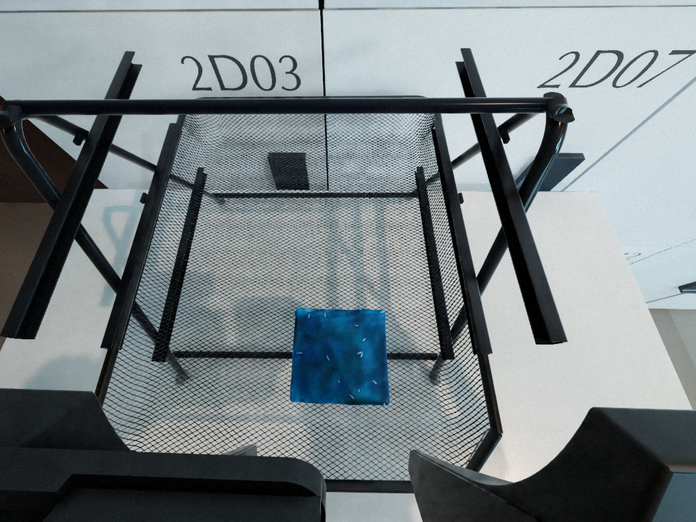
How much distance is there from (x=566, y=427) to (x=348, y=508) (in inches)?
9.68

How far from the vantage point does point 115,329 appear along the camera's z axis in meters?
0.19

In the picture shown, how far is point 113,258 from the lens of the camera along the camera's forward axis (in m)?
0.37

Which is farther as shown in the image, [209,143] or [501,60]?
[209,143]

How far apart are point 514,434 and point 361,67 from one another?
0.42 meters

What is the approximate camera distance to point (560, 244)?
0.41 metres

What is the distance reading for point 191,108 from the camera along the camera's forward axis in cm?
14.3

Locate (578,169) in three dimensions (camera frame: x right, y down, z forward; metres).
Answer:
(0.332, -0.134, 0.436)

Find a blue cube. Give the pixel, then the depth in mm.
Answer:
[335, 348], 173 mm

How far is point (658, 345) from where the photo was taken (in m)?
0.36

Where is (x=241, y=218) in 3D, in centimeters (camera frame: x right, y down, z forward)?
(-16.0, -6.3, 40.1)

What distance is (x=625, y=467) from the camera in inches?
1.72

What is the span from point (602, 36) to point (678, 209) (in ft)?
1.47

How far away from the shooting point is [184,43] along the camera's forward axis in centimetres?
25.7

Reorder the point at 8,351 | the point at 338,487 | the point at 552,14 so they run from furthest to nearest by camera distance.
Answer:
the point at 8,351 → the point at 552,14 → the point at 338,487

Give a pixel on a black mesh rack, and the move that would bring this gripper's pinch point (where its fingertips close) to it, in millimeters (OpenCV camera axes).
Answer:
(110, 117), offset (-170, -202, 59)

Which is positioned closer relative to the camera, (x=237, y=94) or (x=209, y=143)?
(x=237, y=94)

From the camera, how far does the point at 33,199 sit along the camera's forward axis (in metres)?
1.22

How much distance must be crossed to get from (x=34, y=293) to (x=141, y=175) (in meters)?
0.36
